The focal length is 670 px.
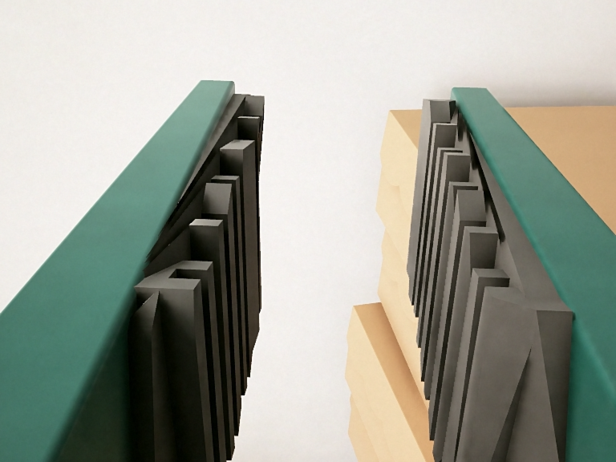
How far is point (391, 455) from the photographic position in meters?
0.437

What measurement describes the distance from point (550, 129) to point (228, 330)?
0.386 m

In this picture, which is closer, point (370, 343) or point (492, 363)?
point (492, 363)

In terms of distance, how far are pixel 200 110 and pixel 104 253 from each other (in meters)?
0.029

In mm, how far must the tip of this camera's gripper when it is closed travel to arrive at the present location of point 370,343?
382

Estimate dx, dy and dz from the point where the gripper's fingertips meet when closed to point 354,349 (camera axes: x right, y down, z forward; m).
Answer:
(0.030, 0.091, 0.402)

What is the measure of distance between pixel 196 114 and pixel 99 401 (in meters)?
0.038

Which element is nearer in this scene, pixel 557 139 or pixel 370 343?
pixel 557 139

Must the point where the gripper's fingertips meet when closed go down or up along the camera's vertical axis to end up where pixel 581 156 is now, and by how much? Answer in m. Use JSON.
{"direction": "up", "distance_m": 0.036}

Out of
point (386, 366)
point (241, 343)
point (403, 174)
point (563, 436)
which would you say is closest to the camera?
point (563, 436)

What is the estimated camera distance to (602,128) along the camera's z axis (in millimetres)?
410

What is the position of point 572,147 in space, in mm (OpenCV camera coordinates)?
(152, -48, 385)

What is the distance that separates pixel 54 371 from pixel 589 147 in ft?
1.308

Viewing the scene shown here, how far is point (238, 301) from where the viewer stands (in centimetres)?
5.9

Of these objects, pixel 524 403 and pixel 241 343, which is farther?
pixel 241 343

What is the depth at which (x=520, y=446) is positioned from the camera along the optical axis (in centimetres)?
4.1

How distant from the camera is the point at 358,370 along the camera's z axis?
0.477 m

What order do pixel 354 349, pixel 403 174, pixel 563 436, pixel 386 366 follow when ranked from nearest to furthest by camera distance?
pixel 563 436 < pixel 403 174 < pixel 386 366 < pixel 354 349

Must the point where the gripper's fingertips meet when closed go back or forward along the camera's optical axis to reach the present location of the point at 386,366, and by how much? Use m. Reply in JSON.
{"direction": "forward", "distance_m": 0.353}

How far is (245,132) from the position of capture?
6.7 centimetres

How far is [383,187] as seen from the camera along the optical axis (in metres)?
0.433

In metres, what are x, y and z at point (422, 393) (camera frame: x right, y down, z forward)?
(0.070, 0.100, 0.413)

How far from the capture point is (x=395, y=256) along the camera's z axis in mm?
443

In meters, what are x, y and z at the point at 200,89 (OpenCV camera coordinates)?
(-0.012, -0.016, 0.074)

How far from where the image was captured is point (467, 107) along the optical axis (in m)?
0.070

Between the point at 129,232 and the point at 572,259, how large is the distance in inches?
1.14

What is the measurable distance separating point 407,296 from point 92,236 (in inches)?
15.22
